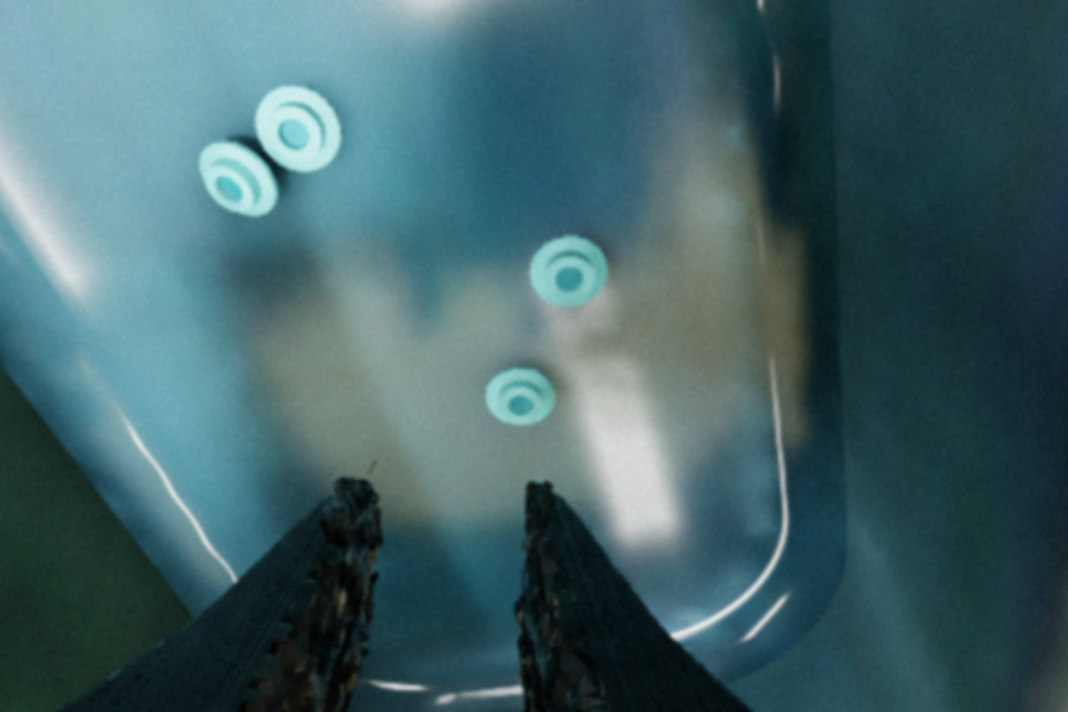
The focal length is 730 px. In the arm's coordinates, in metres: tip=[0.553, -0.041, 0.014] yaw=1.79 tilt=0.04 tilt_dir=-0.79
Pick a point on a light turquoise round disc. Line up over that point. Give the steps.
Light turquoise round disc: at (531, 394)
Where the gripper would land: (465, 388)
Offset right in the picture ≈ 0.012 m
Offset up in the picture ≈ 0.002 m
Picture right, in the arm's axes = (cos(yaw), sin(yaw)) = (cos(1.79), sin(1.79)) = (-0.217, 0.976)
Picture up, in the arm's axes = (-sin(yaw), cos(yaw)) = (-0.976, -0.217)
Move = offset right × picture right + offset up × picture up = 0.012 × (-0.217, 0.976) + 0.002 × (-0.976, -0.217) = (-0.005, 0.011) m
Target = tip + move = (0.553, -0.041) + (-0.005, 0.011) = (0.548, -0.030) m
Distance to move = √((-0.005)² + 0.011²) = 0.012 m
Lined up to begin with (within 0.02 m)? 0.012 < 0.02, so yes
